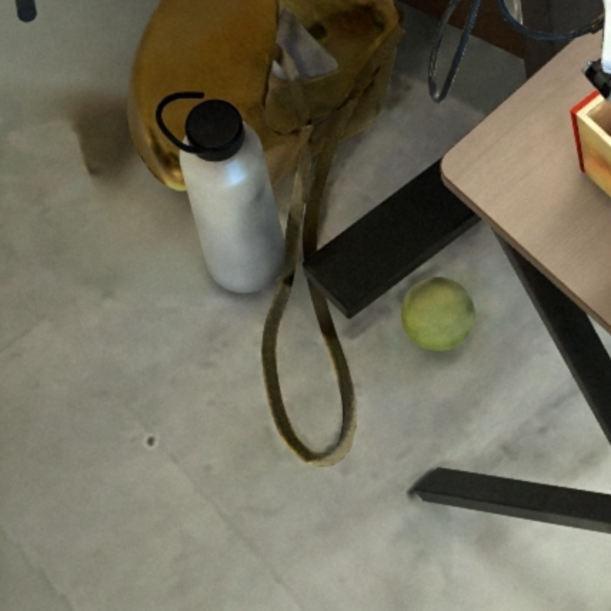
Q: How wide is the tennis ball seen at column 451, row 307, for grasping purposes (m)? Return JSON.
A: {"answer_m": 0.06}
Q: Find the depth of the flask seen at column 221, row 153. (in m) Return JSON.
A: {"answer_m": 4.90}
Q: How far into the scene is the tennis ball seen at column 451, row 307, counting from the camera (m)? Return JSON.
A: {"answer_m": 5.06}
